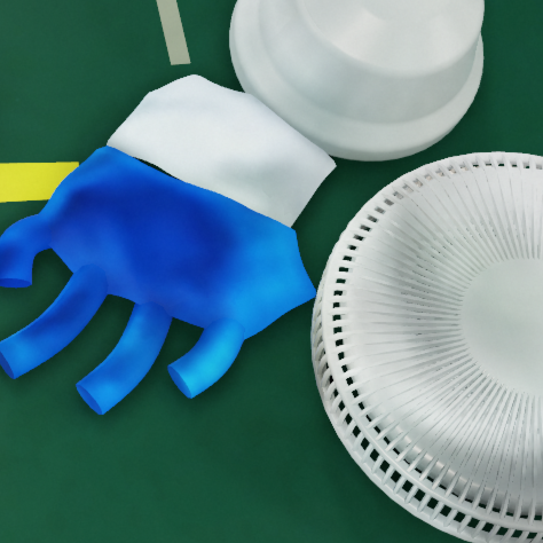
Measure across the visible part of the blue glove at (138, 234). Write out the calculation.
True size ≈ 13.5 cm
Endpoints: (76, 168), (242, 343)
Size in the image = √((242 − 76)² + (343 − 168)²) = 241 px
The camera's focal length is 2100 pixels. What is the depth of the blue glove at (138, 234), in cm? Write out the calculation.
Distance from the camera = focal length × true size ÷ size in the image = 2100 × 13.5 ÷ 241 = 117.6 cm
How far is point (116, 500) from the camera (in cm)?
112.4
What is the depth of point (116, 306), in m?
1.163
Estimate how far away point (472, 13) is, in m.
1.176
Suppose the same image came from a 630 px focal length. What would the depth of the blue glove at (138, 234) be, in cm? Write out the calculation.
Distance from the camera = focal length × true size ÷ size in the image = 630 × 13.5 ÷ 241 = 35.3 cm
